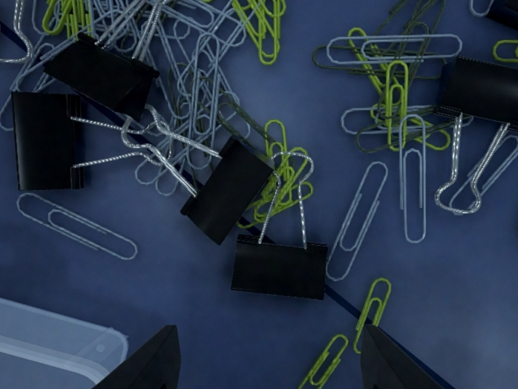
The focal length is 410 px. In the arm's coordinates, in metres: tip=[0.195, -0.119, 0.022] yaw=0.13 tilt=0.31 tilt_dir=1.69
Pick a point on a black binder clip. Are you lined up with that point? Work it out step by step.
Black binder clip: pixel (273, 272)
Where the gripper would land: (271, 291)
Error right in the image ≈ 0.001 m
Error up in the image ≈ 0.012 m
Image right, in the arm's axes = (cos(yaw), sin(yaw)) = (cos(0.13), sin(0.13)) = (0.992, 0.130)
Image up, in the arm's axes = (-sin(yaw), cos(yaw)) = (-0.130, 0.992)
Move = error right * image right + error up * image up = 0.001 * (0.992, 0.130) + 0.012 * (-0.130, 0.992) = (-0.001, 0.012) m
New position = tip + move = (0.195, -0.119) + (-0.001, 0.012) = (0.194, -0.107) m
Length of the move = sqrt((-0.001)^2 + 0.012^2) = 0.012 m
Lined up (within 0.02 m)? 0.012 < 0.02, so yes
